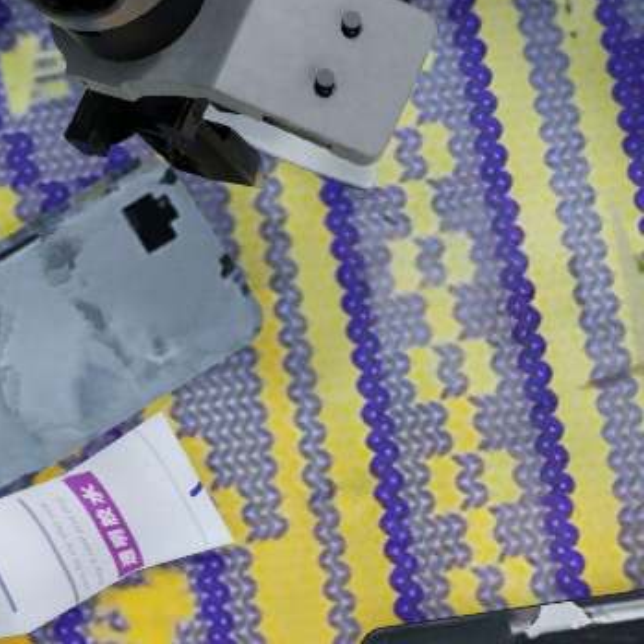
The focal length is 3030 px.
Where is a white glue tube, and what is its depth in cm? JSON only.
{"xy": [52, 560], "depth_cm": 100.2}
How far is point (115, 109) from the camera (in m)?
0.964
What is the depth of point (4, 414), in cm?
103.0
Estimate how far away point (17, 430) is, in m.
1.028
